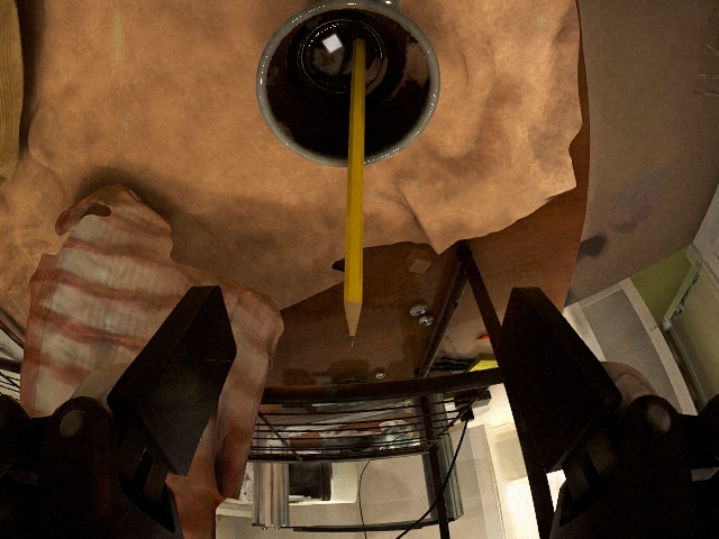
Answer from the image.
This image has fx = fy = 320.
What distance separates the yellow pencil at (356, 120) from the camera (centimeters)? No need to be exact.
~14 centimetres
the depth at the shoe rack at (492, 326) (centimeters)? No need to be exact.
~25 centimetres
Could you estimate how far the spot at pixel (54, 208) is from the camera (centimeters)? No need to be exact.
~22 centimetres
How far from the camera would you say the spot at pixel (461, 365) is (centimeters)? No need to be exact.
~52 centimetres
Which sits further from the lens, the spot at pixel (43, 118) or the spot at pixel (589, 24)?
the spot at pixel (589, 24)
